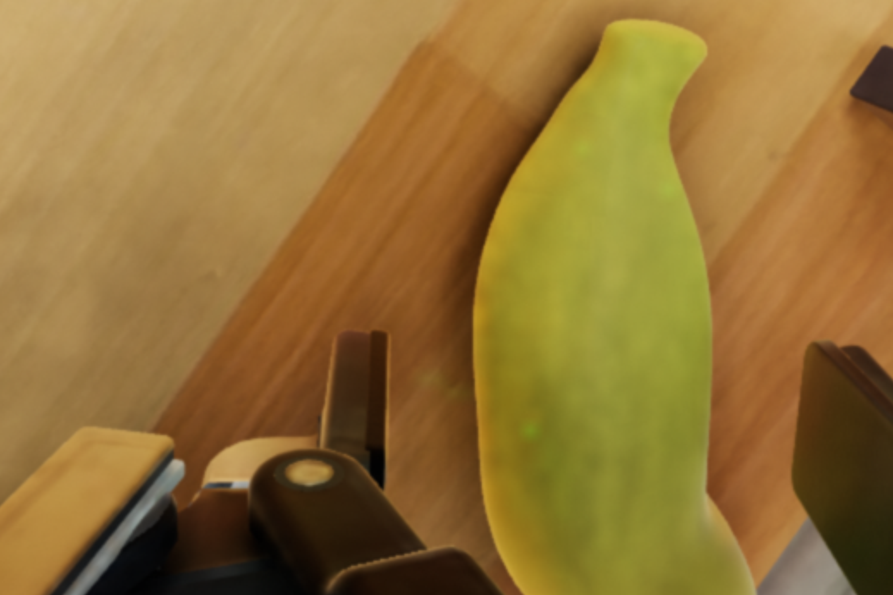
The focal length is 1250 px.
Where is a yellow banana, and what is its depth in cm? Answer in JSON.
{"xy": [566, 344], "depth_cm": 15.2}
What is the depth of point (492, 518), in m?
0.170
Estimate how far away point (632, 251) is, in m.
0.152
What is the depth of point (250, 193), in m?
0.165
